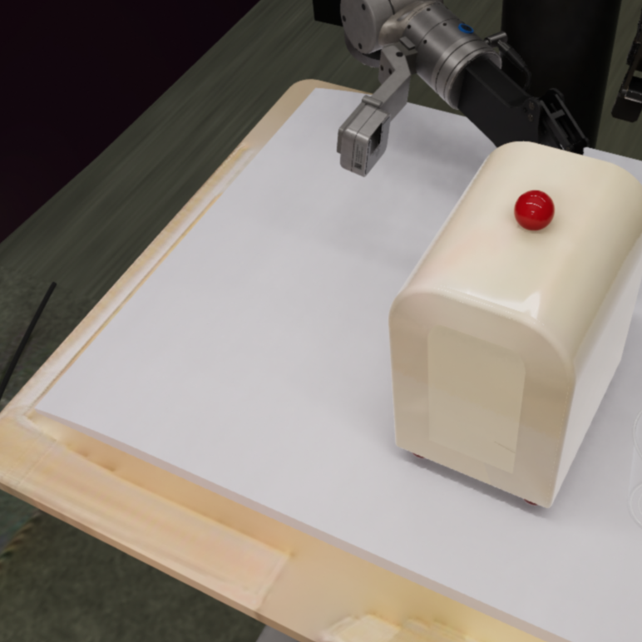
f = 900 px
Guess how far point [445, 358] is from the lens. 22.5 inches.
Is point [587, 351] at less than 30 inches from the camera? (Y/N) Y.
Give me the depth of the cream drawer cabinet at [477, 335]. 21.2 inches.
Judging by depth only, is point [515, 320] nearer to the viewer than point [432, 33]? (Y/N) Y.
